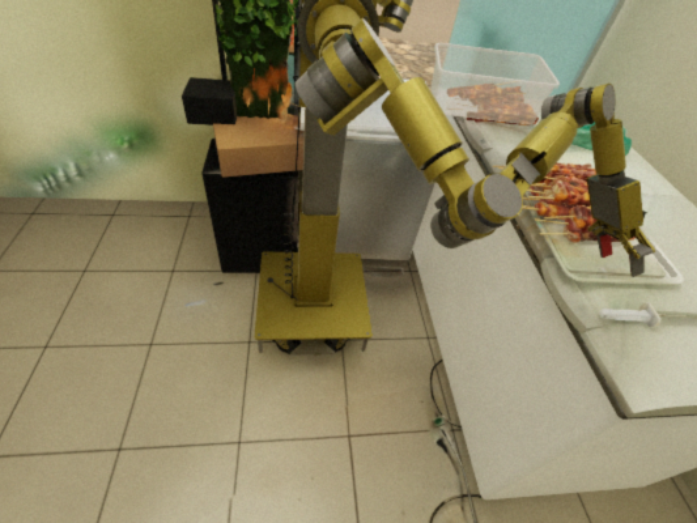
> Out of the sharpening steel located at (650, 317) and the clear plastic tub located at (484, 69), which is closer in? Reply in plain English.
Depth-wise, of the sharpening steel located at (650, 317) and the clear plastic tub located at (484, 69), the nearer is the sharpening steel.
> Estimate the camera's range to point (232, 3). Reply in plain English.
From the lens, point (232, 3) is about 1.35 m away.
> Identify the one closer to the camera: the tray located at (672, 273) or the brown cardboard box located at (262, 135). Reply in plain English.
Of the brown cardboard box located at (262, 135) and the tray located at (672, 273), the one nearer the lens is the tray.
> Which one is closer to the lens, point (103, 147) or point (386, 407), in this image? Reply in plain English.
In the depth comparison of point (103, 147) and point (386, 407), the closer one is point (386, 407).
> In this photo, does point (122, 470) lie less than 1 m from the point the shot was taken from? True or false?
false
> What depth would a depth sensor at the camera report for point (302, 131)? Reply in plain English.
Measured from the camera, point (302, 131) is 1.63 m away.
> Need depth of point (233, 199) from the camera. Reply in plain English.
The distance between the lens and point (233, 199) is 1.73 m.
